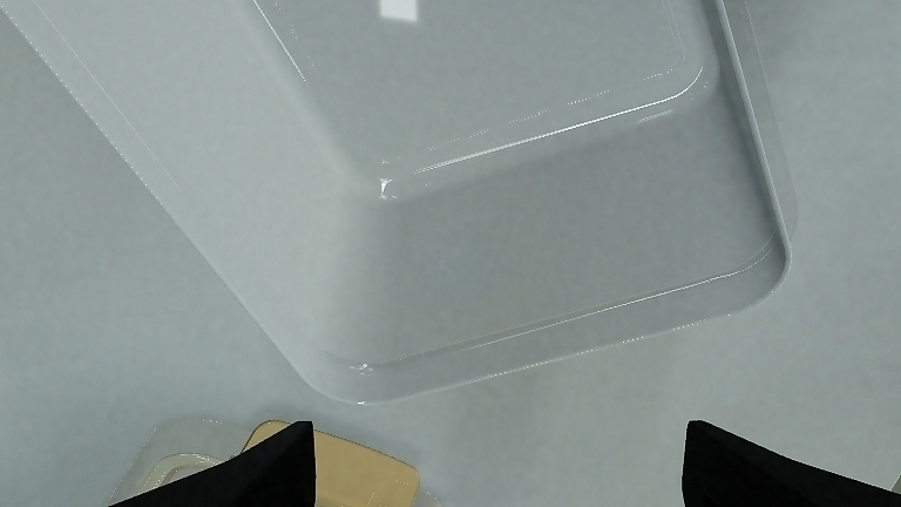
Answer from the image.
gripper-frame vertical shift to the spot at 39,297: Down 3 cm
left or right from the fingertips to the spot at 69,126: Left
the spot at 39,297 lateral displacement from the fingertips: Left 13 cm
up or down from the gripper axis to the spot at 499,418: Down
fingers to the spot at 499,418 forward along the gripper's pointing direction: 15 cm
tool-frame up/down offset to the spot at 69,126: Up 3 cm
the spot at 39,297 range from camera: 32 cm
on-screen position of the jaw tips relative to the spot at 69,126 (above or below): Below
